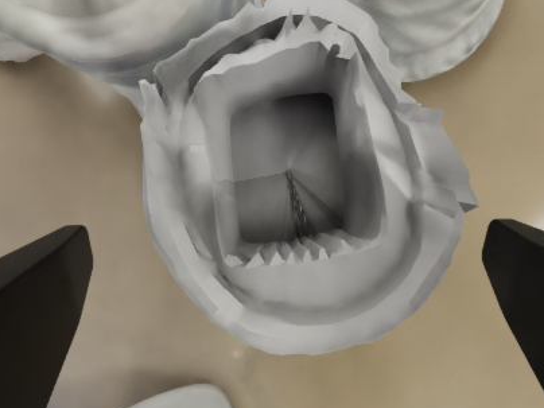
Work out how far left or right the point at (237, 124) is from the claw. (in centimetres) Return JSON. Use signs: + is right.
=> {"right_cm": -1.1}
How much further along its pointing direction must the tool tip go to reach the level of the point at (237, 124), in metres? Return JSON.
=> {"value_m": 0.012}
